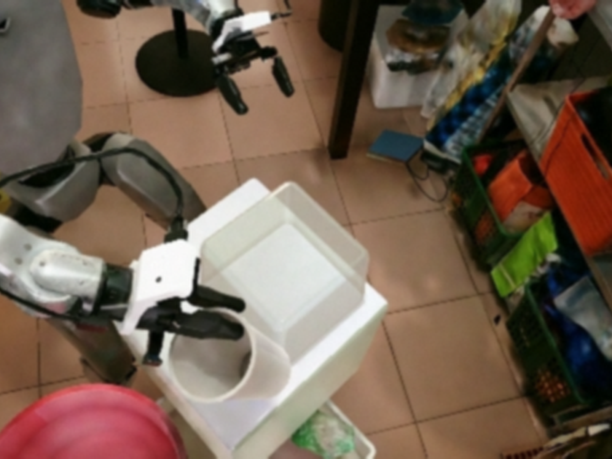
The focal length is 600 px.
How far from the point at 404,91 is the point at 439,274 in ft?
2.100

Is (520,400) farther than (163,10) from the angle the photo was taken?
No

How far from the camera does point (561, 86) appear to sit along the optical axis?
152.3 cm

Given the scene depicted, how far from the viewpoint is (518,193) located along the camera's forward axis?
1.466 metres

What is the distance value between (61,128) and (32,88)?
0.113 meters

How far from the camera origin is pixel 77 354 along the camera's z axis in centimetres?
155.6

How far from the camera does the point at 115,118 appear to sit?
6.437ft

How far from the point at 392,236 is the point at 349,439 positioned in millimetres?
843

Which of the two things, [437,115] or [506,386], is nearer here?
[506,386]

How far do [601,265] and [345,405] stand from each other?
2.289ft

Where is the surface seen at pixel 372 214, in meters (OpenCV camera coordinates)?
(0.202, -0.046, 1.848)

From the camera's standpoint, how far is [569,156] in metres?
1.236

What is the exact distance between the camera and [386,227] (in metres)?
1.829

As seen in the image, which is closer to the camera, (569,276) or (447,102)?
(569,276)

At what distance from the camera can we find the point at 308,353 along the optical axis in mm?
829

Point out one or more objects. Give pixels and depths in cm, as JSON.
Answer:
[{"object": "lime green packet", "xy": [520, 263], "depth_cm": 154.6}, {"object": "blue book", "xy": [389, 149], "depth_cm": 195.0}]

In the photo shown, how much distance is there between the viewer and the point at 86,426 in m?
0.932

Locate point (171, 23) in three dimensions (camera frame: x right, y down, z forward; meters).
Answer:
(-0.492, -0.754, 2.211)
